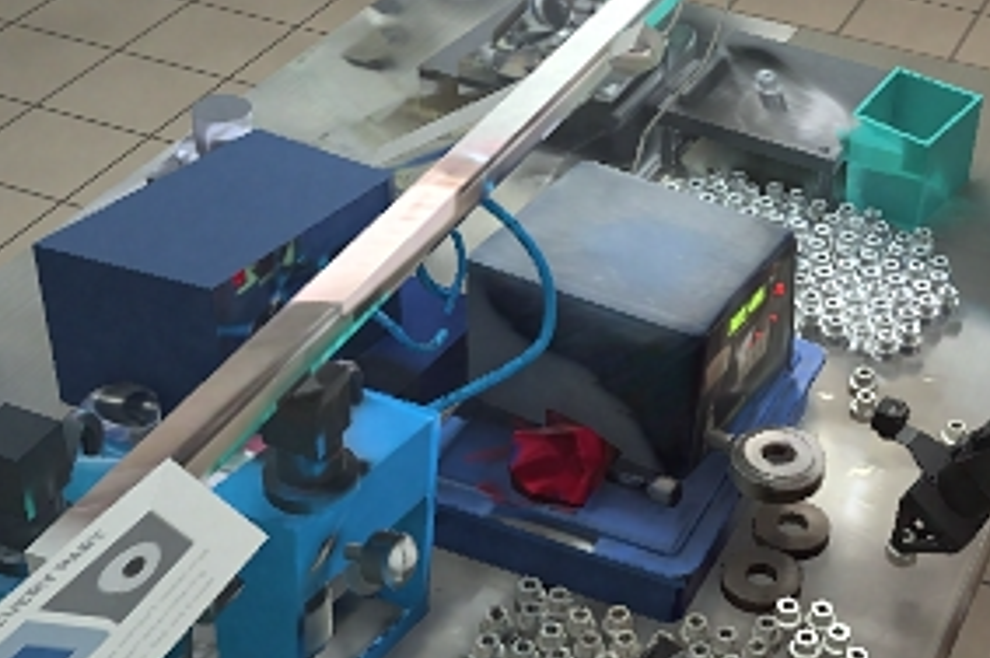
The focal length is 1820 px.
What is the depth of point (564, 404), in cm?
169.9
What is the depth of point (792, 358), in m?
1.82
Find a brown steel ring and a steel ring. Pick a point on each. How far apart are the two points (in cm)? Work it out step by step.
Brown steel ring: at (746, 561), depth ≈ 168.2 cm
Steel ring: at (767, 470), depth ≈ 164.7 cm
Gap across the image ≈ 8.9 cm
Depth gap = 168.2 − 164.7 = 3.5 cm
Straight-line distance = √(gap across the image² + depth gap²) = √(8.9² + 3.5²) = 9.6 cm
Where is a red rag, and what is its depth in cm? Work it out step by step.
Location: (540, 467)
Opposite edges: (514, 432), (594, 489)
Size in pixels = √((594 − 514)² + (489 − 432)²) = 98 px
Real size ≈ 8.9 cm
Depth = focal length × real size ÷ size in pixels = 1820 × 8.9 ÷ 98 = 165.3 cm
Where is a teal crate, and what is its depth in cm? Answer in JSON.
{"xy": [907, 152], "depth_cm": 216.3}
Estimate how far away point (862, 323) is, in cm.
200.3
